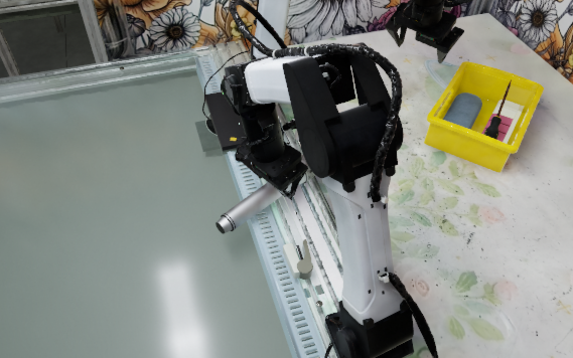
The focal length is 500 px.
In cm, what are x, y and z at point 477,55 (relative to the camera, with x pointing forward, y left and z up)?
(129.9, -49.2, 31.7)

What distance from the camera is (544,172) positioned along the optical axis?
1017 mm

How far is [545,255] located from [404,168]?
29.4 cm

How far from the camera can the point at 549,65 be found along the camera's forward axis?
1.273m

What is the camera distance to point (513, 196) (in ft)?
3.184

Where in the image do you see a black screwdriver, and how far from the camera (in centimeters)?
(494,123), 104.1 centimeters

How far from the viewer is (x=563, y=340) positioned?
77.5 cm

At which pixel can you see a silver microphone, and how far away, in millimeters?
(227, 219), 871 millimeters

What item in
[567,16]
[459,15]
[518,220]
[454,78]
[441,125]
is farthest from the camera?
[459,15]

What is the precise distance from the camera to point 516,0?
1383 mm

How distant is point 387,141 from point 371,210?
3.41 inches

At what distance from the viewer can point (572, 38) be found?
1.233 m

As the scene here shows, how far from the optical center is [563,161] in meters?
1.040

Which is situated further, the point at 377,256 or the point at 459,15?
the point at 459,15

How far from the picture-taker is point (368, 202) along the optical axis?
0.538 m

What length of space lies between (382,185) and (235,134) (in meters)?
0.565

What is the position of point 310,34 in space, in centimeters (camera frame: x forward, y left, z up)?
(138.4, -6.7, 40.0)

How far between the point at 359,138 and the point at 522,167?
0.660 meters

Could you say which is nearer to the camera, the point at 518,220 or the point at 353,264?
the point at 353,264
